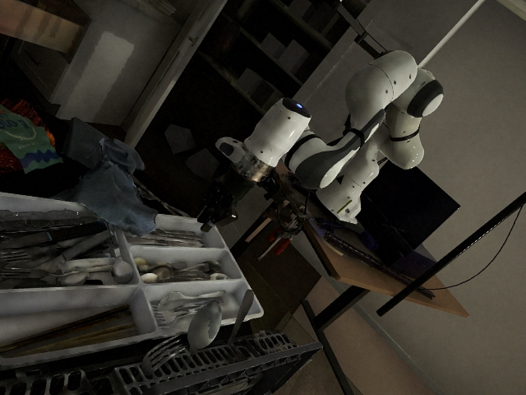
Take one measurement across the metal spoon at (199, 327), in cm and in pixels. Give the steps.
True span ≈ 3.8 cm
Edges: (190, 323), (216, 335)
Span in the image = sqrt((216 - 190)^2 + (335 - 323)^2) = 29 px
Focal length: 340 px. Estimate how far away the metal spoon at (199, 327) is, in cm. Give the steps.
Distance = focal length * true span / span in the image = 340 * 3.8 / 29 = 44.6 cm
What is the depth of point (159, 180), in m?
2.43
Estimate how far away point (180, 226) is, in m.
0.84
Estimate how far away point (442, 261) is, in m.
1.19
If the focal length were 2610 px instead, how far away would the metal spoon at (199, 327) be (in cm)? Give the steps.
Distance = focal length * true span / span in the image = 2610 * 3.8 / 29 = 342.0 cm
